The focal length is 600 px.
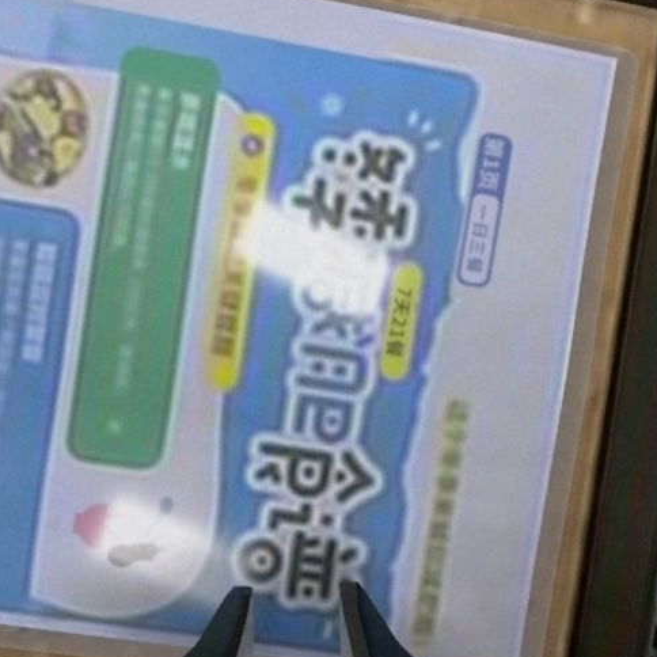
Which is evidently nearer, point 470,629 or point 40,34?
point 40,34

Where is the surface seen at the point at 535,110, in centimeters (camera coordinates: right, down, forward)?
(6.6, -7.0, 19.3)

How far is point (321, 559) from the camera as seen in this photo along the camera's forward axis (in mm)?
190

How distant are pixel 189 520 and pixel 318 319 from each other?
7.5 cm

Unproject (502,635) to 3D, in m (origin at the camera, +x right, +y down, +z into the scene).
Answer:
(0.056, 0.100, 0.198)

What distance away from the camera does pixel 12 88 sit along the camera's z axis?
0.175m

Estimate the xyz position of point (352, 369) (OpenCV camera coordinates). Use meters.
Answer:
(0.007, 0.013, 0.189)

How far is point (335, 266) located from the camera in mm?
188

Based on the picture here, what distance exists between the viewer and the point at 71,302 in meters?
0.179

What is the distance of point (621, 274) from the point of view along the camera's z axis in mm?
199

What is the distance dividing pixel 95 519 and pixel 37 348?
0.183 ft

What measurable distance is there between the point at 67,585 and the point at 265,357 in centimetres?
9.3

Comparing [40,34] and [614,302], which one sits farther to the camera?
[614,302]

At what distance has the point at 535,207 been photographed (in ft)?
0.636

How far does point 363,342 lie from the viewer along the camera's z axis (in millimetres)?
189

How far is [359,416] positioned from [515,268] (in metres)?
0.069

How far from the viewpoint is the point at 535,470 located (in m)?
0.197

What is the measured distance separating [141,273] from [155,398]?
1.53 inches

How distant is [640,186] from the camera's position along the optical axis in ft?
0.651
